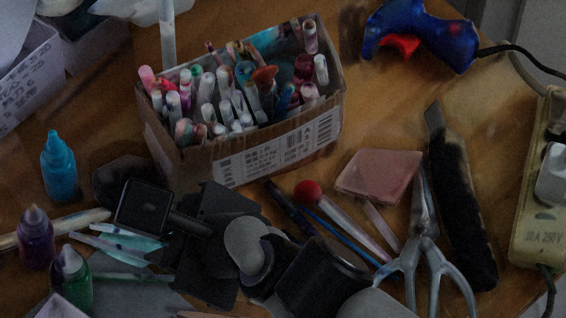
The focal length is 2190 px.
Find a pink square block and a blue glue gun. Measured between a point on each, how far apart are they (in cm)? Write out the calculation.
Pink square block: pixel (380, 184), depth ≈ 204.5 cm
Blue glue gun: pixel (412, 20), depth ≈ 211.8 cm
Difference in the image plane ≈ 16.1 cm
Depth difference = 211.8 - 204.5 = 7.3 cm
Total distance = √(difference in the image plane² + depth difference²) = √(16.1² + 7.3²) = 17.7 cm
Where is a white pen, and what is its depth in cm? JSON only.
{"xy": [126, 250], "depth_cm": 201.0}
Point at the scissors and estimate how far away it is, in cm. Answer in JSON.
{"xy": [424, 204], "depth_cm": 204.2}
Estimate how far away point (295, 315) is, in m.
1.761
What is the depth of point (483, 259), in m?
2.011
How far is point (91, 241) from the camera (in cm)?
201.2
